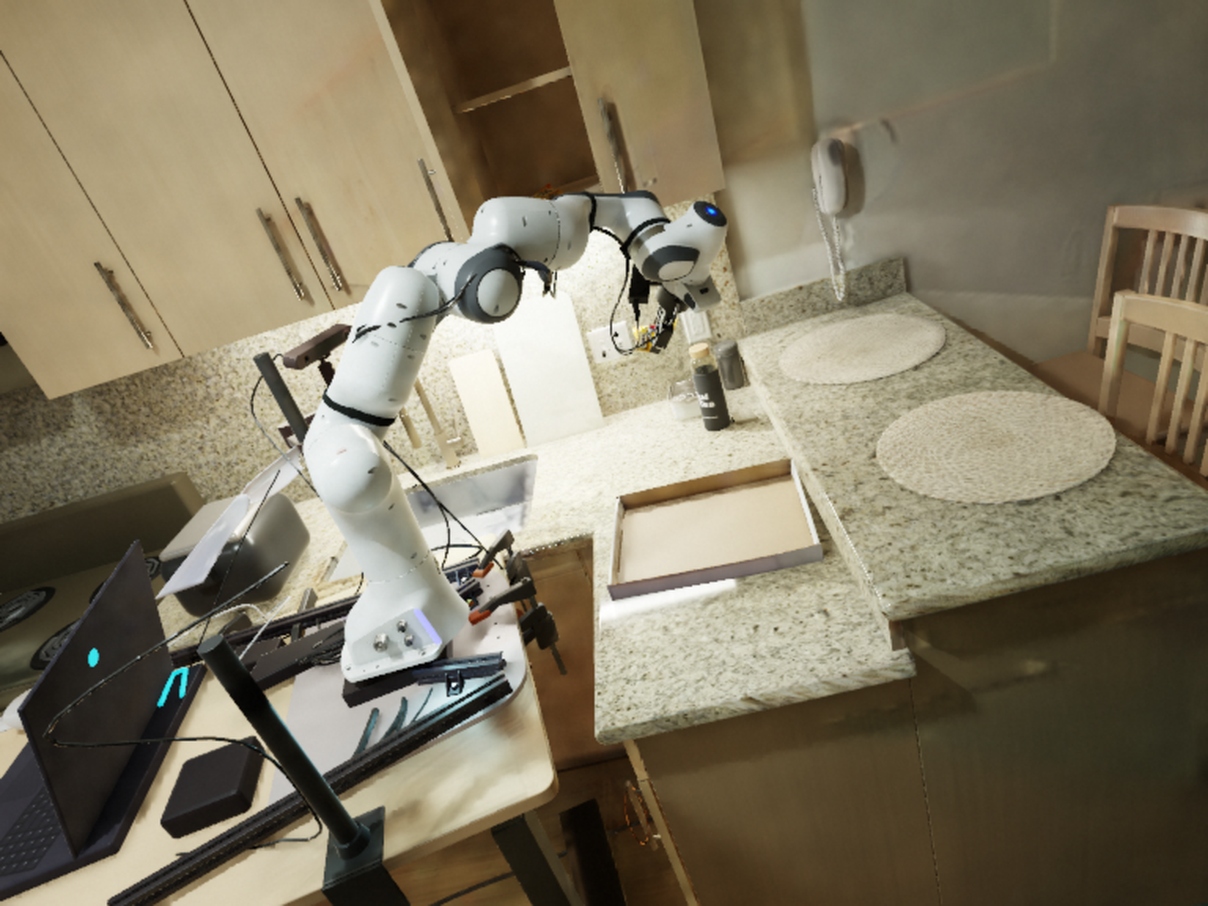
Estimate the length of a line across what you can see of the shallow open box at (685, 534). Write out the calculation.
True size ≈ 41.4 cm
Edge pixels: (612, 550), (808, 508)
Apparent size = √((808 - 612)² + (550 - 508)²) = 200 px
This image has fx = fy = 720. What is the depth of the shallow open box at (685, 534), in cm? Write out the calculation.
Depth = focal length · true size / apparent size = 720 · 41.4 / 200 = 149.0 cm
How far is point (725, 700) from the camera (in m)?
1.124
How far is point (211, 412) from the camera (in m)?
2.153
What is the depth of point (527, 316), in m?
2.020
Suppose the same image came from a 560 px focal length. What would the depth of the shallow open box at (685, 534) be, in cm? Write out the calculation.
Depth = focal length · true size / apparent size = 560 · 41.4 / 200 = 115.9 cm
